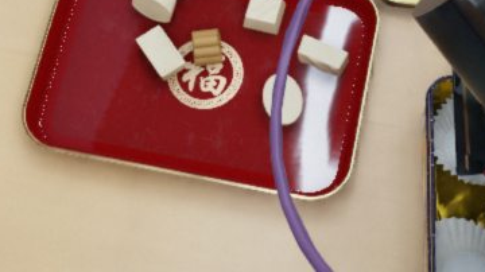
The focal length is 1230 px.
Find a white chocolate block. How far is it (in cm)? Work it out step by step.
Location: (159, 58)
Edges: (147, 32), (176, 73)
Size in pixels = sqrt((176 - 147)**2 + (73 - 32)**2) = 50 px
Physical size ~ 3.8 cm
Depth = focal length * physical size / size in pixels = 1230 * 3.8 / 50 = 93.5 cm
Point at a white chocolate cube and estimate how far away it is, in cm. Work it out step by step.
Location: (268, 10)
Edges: (248, 8), (282, 16)
Size in pixels = sqrt((282 - 248)**2 + (16 - 8)**2) = 35 px
Physical size ~ 2.7 cm
Depth = focal length * physical size / size in pixels = 1230 * 2.7 / 35 = 94.9 cm
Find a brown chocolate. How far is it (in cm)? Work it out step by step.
Location: (208, 43)
Edges: (205, 29), (208, 64)
Size in pixels = sqrt((208 - 205)**2 + (64 - 29)**2) = 35 px
Physical size ~ 2.5 cm
Depth = focal length * physical size / size in pixels = 1230 * 2.5 / 35 = 87.9 cm
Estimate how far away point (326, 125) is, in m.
0.88
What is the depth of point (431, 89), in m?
0.83
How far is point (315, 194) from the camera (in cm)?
85.7
